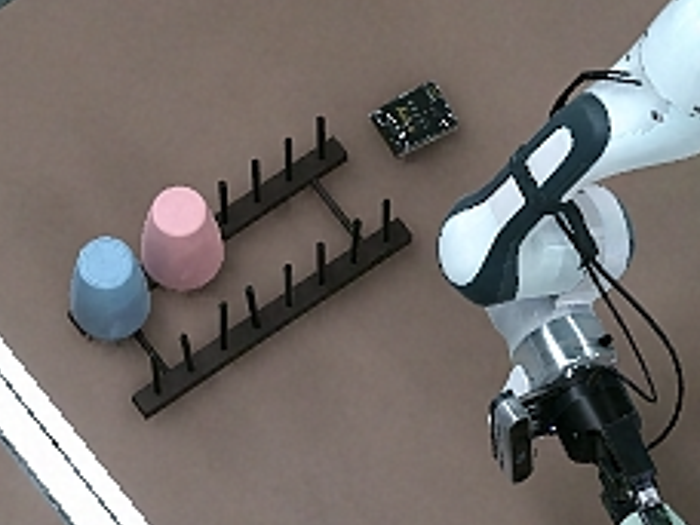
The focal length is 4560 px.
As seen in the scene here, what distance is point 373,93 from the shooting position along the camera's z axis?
4573 millimetres

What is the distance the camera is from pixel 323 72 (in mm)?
4583

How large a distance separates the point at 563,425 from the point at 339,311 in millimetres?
448

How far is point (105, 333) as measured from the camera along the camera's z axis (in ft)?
14.553

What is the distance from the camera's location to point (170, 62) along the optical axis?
15.049ft

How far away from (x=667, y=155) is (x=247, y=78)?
0.752m

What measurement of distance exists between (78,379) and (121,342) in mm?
57

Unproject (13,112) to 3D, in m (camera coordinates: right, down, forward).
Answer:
(-0.337, -0.151, 4.566)

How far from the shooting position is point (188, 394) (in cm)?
444.8

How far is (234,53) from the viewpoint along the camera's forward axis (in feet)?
15.061

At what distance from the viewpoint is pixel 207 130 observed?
4.558 metres

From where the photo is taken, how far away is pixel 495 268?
4023 mm

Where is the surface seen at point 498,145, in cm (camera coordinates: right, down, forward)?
(14.8, -11.6, 455.0)
